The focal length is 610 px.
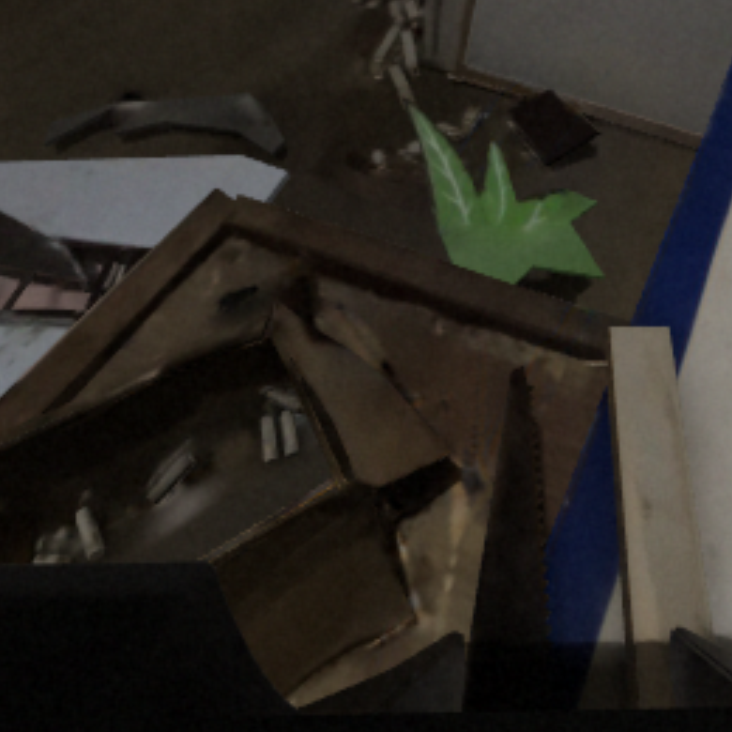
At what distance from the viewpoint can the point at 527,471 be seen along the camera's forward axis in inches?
10.05

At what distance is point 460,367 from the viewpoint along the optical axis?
1.172 feet

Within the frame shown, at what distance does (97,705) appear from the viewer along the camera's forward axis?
0.047 metres

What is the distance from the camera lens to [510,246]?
0.672 metres

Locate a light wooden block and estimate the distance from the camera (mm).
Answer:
(643, 499), 223 mm

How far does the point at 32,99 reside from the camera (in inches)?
60.46

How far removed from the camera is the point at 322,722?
0.041m

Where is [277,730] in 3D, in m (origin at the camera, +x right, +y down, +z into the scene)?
(-0.003, 0.018, 0.041)

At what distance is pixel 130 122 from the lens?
1.355 m

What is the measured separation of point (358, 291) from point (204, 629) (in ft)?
1.132

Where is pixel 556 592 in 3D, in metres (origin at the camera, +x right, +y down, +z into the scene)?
(0.076, 0.079, 0.244)

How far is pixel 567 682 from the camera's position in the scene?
23.3cm
